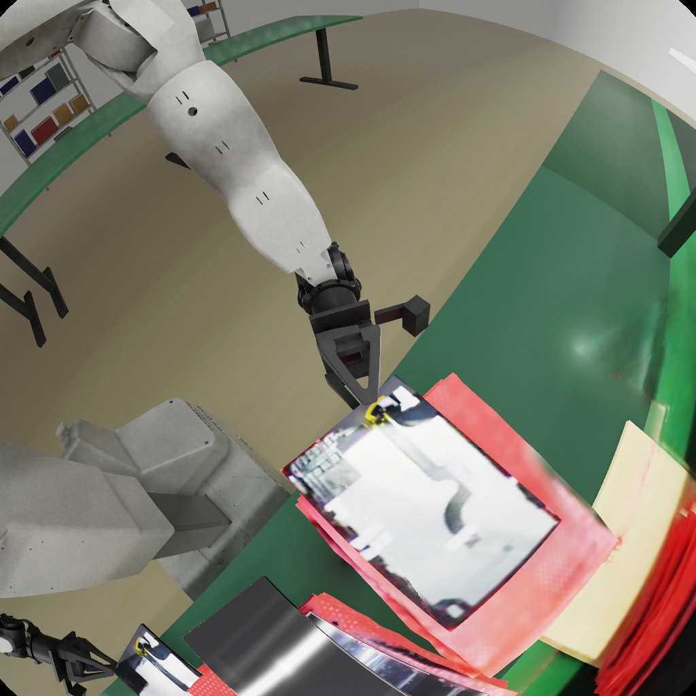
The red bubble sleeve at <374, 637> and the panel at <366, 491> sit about eighteen centimetres from each other.
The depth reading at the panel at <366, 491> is twenty-nine centimetres.
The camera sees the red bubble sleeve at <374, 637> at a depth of twenty-six centimetres.
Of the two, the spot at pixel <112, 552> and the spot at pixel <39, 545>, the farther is the spot at pixel <112, 552>.
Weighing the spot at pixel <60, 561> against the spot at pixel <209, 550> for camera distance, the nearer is the spot at pixel <60, 561>.
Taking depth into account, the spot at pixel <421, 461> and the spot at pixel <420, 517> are six centimetres apart.
